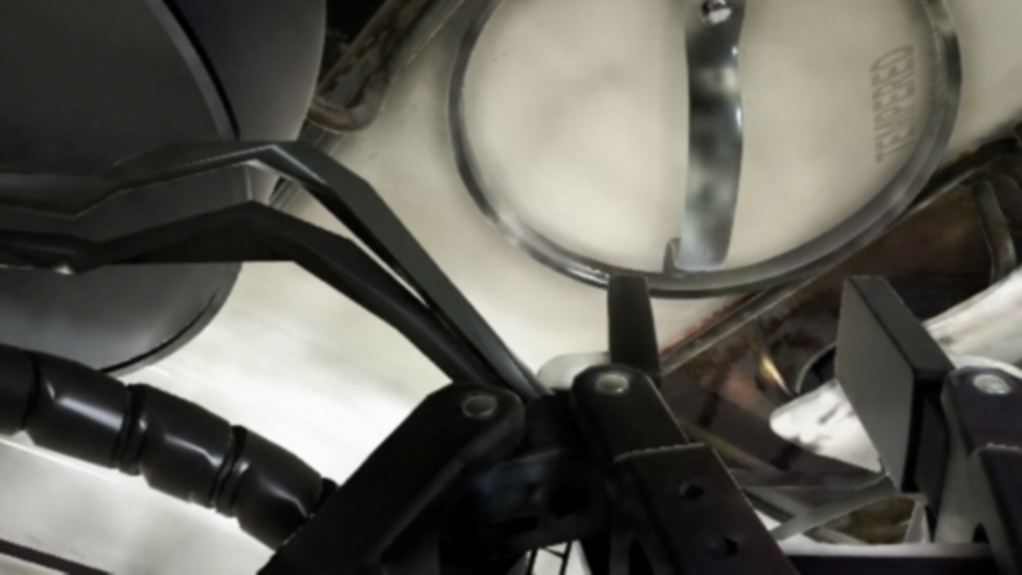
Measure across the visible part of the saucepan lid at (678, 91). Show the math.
Actual size ≈ 16.2 cm
Edge pixels: (447, 91), (960, 91)
Size in pixels = 960 − 447 = 513 px
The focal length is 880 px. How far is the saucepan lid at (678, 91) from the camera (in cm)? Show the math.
Distance = focal length × actual size / size in pixels = 880 × 16.2 / 513 = 27.8 cm
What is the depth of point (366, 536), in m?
0.093
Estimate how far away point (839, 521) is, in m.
0.488
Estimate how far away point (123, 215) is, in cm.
25.3
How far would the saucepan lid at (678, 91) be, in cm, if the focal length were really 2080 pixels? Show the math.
Distance = focal length × actual size / size in pixels = 2080 × 16.2 / 513 = 65.7 cm
